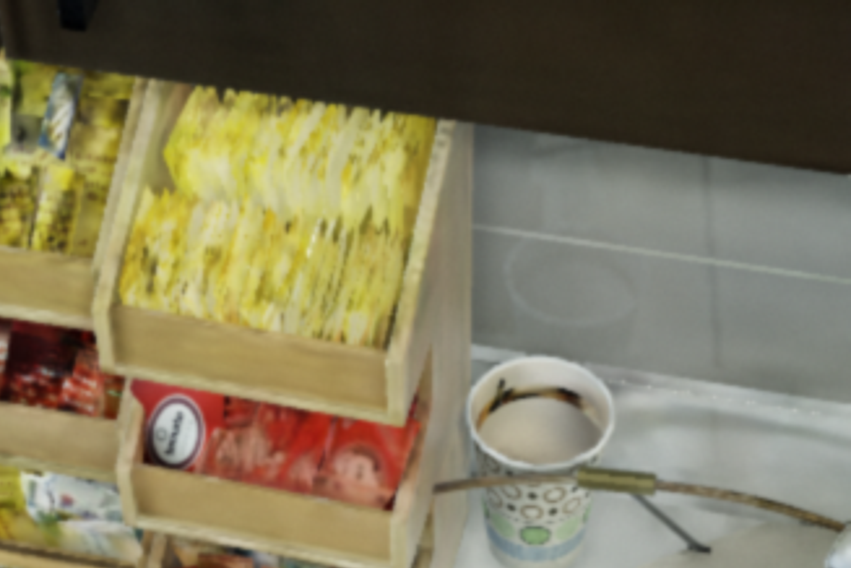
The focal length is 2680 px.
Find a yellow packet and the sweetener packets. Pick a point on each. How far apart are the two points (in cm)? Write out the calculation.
Yellow packet: at (55, 227), depth ≈ 144.9 cm
Sweetener packets: at (232, 282), depth ≈ 137.8 cm
Difference in the image plane ≈ 10.0 cm
Depth difference = 144.9 - 137.8 = 7.1 cm
Straight-line distance = √(difference in the image plane² + depth difference²) = √(10.0² + 7.1²) = 12.3 cm
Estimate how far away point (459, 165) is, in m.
1.413
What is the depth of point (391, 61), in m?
1.022
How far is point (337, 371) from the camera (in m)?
1.373
